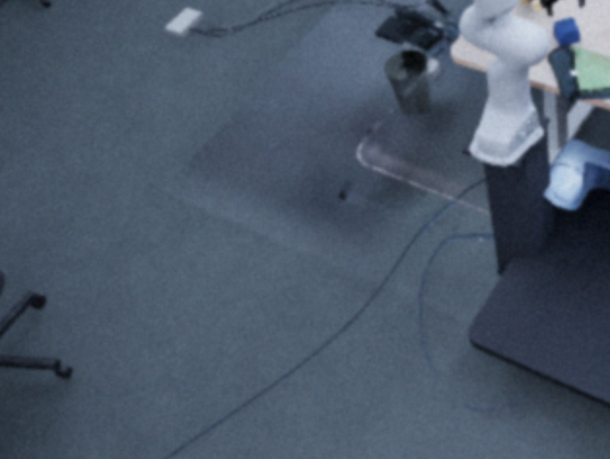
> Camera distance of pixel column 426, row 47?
3.78 m.
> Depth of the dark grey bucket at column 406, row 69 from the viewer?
3.57 m.
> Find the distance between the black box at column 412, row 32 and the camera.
3.89 m.
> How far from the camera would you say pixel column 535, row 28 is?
2.15 m.
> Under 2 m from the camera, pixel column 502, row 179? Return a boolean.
False
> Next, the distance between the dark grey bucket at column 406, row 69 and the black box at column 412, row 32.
0.39 m.
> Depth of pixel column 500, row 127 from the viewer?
2.37 m.
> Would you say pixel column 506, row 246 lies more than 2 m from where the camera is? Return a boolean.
True
